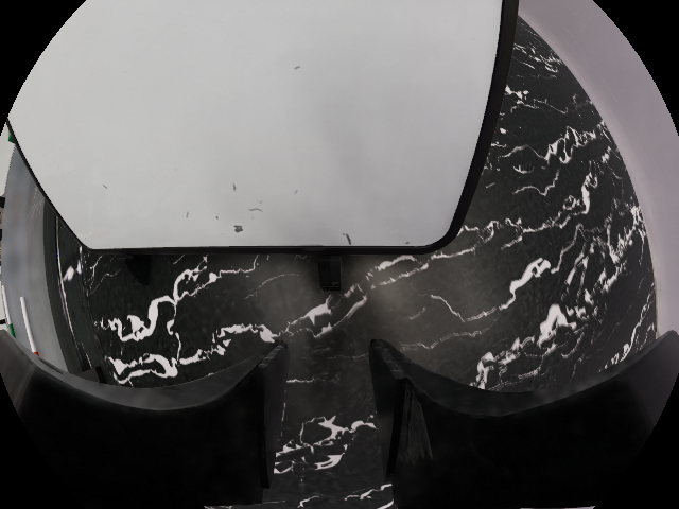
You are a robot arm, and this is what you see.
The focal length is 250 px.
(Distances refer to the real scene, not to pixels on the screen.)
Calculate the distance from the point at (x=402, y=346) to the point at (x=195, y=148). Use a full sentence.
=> A straight line from the point at (x=402, y=346) to the point at (x=195, y=148) would be 16.5 cm long.
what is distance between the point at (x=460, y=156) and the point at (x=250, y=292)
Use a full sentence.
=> The point at (x=250, y=292) lies at a distance from the point at (x=460, y=156) of about 14.8 cm.
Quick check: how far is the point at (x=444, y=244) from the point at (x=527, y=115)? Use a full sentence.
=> From the point at (x=444, y=244) to the point at (x=527, y=115) it is 19.6 cm.
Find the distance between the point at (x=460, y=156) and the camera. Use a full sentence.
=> The estimated depth of the point at (x=460, y=156) from the camera is 8.7 cm.
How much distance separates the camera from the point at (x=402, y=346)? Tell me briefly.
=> The point at (x=402, y=346) sits 15.7 cm from the camera.
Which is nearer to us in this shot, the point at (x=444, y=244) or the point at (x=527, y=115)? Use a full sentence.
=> When the point at (x=444, y=244) and the point at (x=527, y=115) are compared by distance to the camera, the closer is the point at (x=444, y=244).
